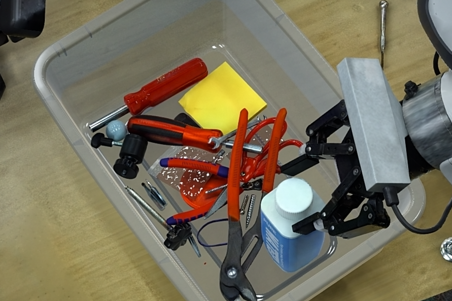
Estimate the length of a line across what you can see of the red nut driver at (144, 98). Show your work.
Actual size ≈ 15.6 cm
Edges: (90, 129), (205, 64)
Size in the image = √((205 − 90)² + (129 − 64)²) = 132 px
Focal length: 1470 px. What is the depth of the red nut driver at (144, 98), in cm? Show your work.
Depth = focal length × actual size ÷ size in the image = 1470 × 15.6 ÷ 132 = 173.7 cm
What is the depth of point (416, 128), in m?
1.389
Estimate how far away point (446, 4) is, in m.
1.348
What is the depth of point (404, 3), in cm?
179.8
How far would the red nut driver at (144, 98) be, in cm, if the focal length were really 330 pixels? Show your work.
Depth = focal length × actual size ÷ size in the image = 330 × 15.6 ÷ 132 = 39.0 cm
